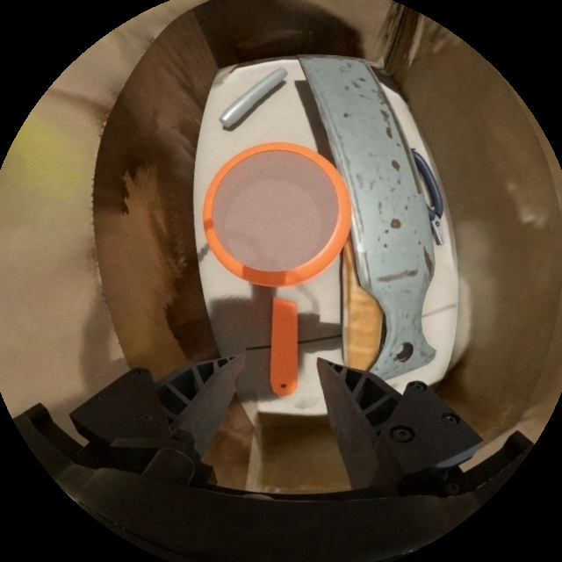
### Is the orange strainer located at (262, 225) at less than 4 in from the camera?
no

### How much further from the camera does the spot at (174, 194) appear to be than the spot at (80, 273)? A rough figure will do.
4 in

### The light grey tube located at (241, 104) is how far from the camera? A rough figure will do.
7 in

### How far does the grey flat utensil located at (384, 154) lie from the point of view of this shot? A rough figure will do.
6 in

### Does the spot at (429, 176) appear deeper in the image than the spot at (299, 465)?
yes

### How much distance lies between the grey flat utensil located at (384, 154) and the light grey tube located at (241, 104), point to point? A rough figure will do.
6 in

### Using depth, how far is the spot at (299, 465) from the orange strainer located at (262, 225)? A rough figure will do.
9 in

